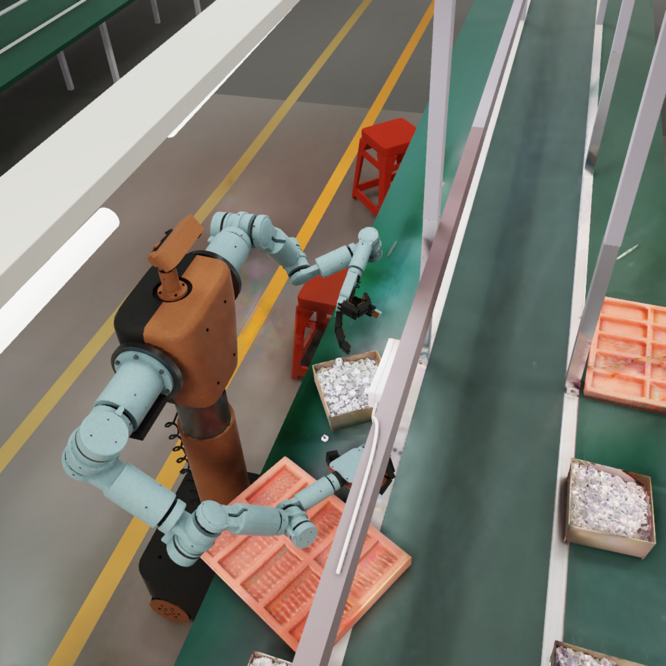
1. In terms of distance from the camera, by what margin does the surface at [538, 232] exceed the cardboard box at pixel [362, 412]?
A. 1.00 meters
B. 0.70 meters
C. 1.43 meters
B. 0.70 meters
2. At what distance from the camera does the green conveyor belt at pixel [451, 462] appear?
A. 1.18 meters
B. 0.46 meters
C. 0.74 meters
D. 1.90 meters
D. 1.90 meters
3. Please identify which of the surface at [415, 557] and the surface at [376, 304] is nearest the camera.
A. the surface at [415, 557]
B. the surface at [376, 304]
A. the surface at [415, 557]
4. Estimate the camera's range to the grey upright post at pixel [609, 261].
A. 5.34 meters
B. 1.00 meters
C. 3.05 meters
D. 1.75 meters
D. 1.75 meters
5. Estimate the camera's range to the surface at [597, 504].
A. 1.69 meters
B. 1.07 meters
C. 0.43 meters
D. 0.68 meters
A. 1.69 meters
6. What is the Euclidean distance between the grey upright post at pixel [609, 261] and the green conveyor belt at pixel [451, 462]?
A. 0.34 meters
B. 0.67 meters
B. 0.67 meters
